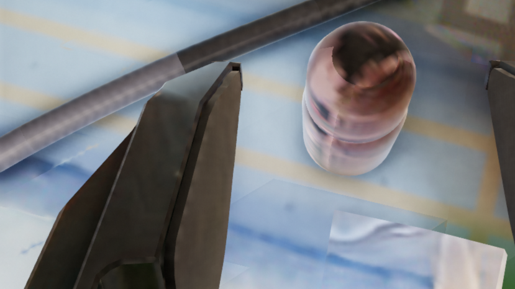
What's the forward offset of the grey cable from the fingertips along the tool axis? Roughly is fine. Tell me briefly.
Still 3 centimetres.

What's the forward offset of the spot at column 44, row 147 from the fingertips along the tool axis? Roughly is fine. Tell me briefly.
Still 1 centimetre.

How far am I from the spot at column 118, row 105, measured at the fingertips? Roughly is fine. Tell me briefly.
My estimate: 6 centimetres.

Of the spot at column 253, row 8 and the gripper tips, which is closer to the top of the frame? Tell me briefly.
The spot at column 253, row 8 is closer to the top edge than the gripper tips.

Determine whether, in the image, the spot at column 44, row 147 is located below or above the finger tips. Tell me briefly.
In the image, the spot at column 44, row 147 is below the finger tips.

